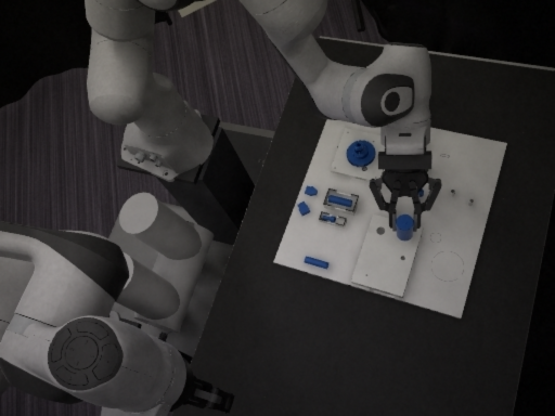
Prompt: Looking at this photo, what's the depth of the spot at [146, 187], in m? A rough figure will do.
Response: 2.3 m

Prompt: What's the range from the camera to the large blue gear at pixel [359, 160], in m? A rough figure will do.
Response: 1.3 m

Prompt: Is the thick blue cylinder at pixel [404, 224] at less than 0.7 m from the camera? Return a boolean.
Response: false

